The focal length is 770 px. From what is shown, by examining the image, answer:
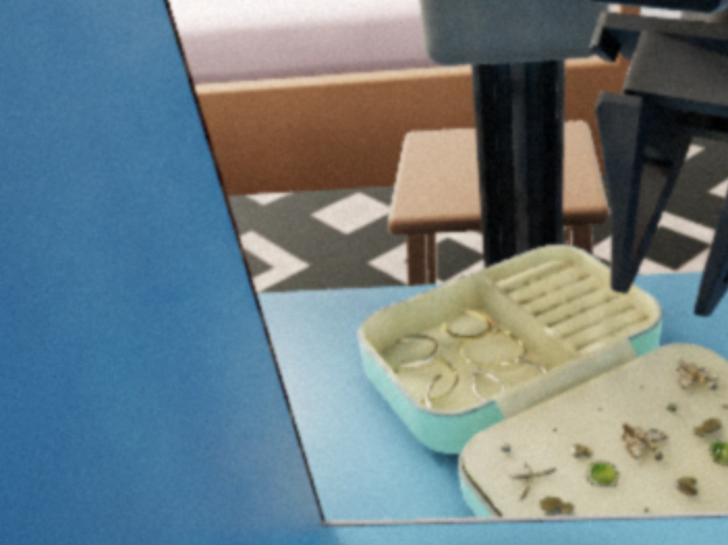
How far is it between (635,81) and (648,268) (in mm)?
1516

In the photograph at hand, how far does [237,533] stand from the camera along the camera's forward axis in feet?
0.237

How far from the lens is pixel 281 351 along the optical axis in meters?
0.502

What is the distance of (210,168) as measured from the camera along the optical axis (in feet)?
0.246

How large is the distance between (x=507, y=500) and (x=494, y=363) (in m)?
0.116

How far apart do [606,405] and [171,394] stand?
0.350 m

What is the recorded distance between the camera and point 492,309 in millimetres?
484

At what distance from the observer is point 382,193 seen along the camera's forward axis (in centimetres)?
220.3

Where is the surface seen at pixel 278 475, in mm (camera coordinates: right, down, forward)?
(-10, 23, 86)

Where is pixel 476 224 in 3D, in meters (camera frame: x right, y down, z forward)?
(0.164, -0.065, 1.120)

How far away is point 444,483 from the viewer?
0.383 m

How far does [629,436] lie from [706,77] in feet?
0.543

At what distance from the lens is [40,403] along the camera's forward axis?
0.149 ft

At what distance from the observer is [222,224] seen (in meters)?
0.077

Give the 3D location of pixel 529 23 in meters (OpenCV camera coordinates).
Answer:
(0.150, -0.216, 0.712)

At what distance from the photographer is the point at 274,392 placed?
0.288 feet

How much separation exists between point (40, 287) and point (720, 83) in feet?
0.924
